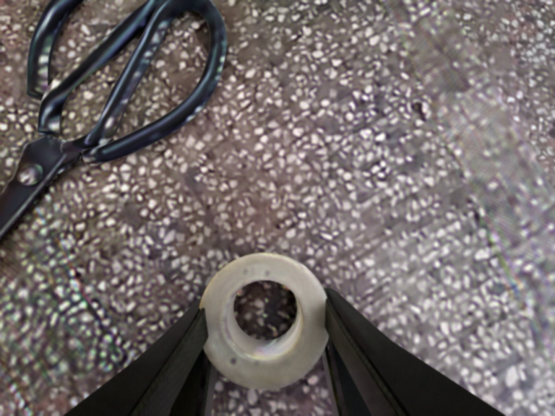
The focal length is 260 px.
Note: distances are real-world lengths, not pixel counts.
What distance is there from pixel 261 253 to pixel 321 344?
34mm

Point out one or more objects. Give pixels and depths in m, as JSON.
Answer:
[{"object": "tape roll", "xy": [243, 357], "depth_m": 0.081}, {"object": "black scissors", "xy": [35, 174], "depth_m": 0.100}]

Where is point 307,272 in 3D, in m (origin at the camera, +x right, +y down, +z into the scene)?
(0.010, 0.021, 0.086)

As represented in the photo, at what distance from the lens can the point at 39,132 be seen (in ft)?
0.342

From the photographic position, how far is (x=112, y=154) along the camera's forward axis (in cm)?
10.4

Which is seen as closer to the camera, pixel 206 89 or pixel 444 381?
pixel 444 381

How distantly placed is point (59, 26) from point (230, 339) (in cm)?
14.6

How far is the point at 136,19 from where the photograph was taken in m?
0.111

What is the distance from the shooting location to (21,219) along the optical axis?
0.102 metres

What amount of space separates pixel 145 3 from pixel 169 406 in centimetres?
14.4

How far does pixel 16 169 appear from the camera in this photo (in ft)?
0.336

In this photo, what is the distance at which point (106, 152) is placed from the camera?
0.103 metres

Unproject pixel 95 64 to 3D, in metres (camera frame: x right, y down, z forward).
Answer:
(-0.076, -0.060, 0.110)

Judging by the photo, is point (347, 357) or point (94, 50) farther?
point (94, 50)

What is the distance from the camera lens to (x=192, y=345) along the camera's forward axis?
0.069 m

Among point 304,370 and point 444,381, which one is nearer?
point 444,381

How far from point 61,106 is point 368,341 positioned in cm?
14.0

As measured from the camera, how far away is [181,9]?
0.373ft
